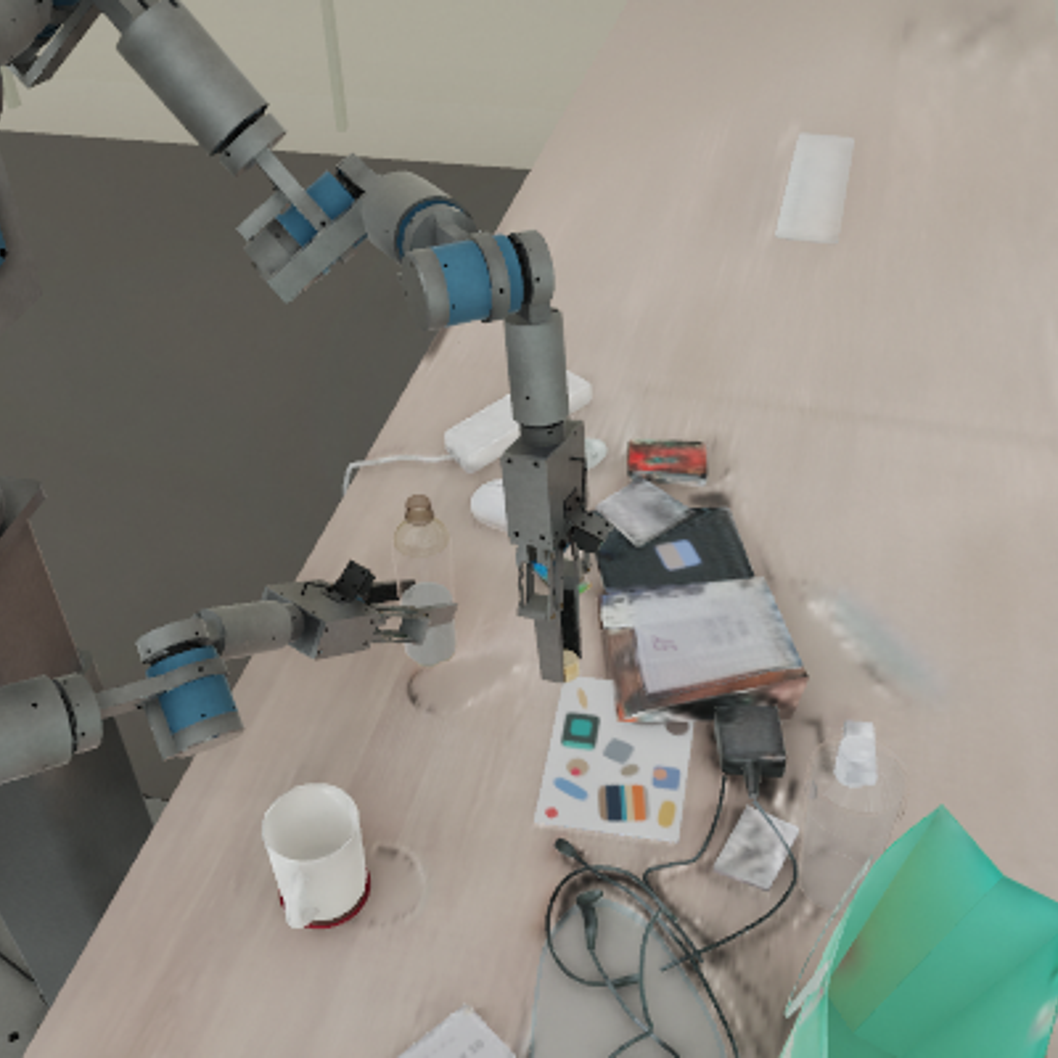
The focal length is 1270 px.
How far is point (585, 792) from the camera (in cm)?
130.8
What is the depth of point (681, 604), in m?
1.487
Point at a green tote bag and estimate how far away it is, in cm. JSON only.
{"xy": [998, 940], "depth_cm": 98.7}
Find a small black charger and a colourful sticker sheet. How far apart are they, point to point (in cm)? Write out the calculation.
Small black charger: at (760, 741), depth ≈ 132.0 cm
Colourful sticker sheet: at (622, 784), depth ≈ 131.5 cm
Difference in the image plane ≈ 15.0 cm
Depth difference = 132.0 - 131.5 = 0.5 cm
Distance = √(difference in the image plane² + depth difference²) = √(15.0² + 0.5²) = 15.0 cm
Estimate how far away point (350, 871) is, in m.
1.162
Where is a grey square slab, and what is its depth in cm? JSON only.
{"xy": [659, 511], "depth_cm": 161.2}
